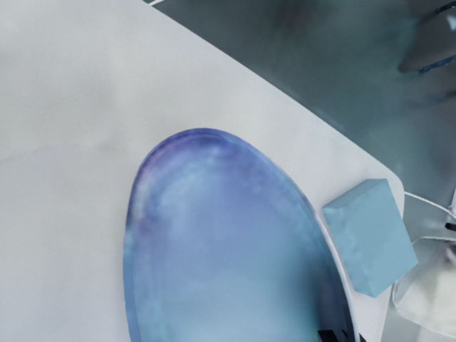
Still short of the light blue block at pixel x=369, y=234 after the jaws advance 0.1 metres straight ahead? Answer: yes
Is the gripper to the left of the light blue block at pixel x=369, y=234 in the image? Answer: yes
by how far is the light blue block at pixel x=369, y=234 above or below the gripper axis in the wrist cam image Answer: up 0.010 metres
